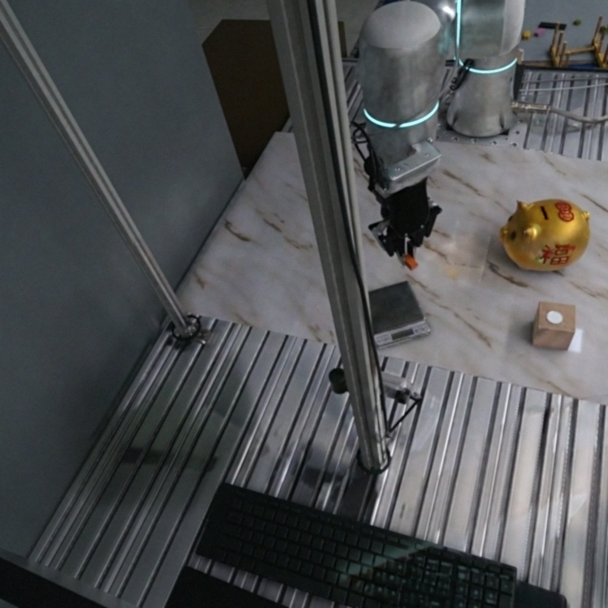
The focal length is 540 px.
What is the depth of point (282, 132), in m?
1.46
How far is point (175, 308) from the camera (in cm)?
101.9
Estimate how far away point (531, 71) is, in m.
1.44
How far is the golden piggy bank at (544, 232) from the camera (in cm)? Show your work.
True span ~ 13.2 cm
Opposite edges: (544, 199), (544, 270)
Span in pixels = 270 - 199 = 71 px
Depth = focal length * true span / span in pixels = 540 * 13.2 / 71 = 100.4 cm
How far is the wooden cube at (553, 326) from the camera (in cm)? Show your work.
True span ~ 8.1 cm
Opposite edges: (551, 348), (557, 303)
Span in pixels = sqrt((557 - 551)**2 + (348 - 303)**2) = 45 px
Depth = focal length * true span / span in pixels = 540 * 8.1 / 45 = 97.2 cm
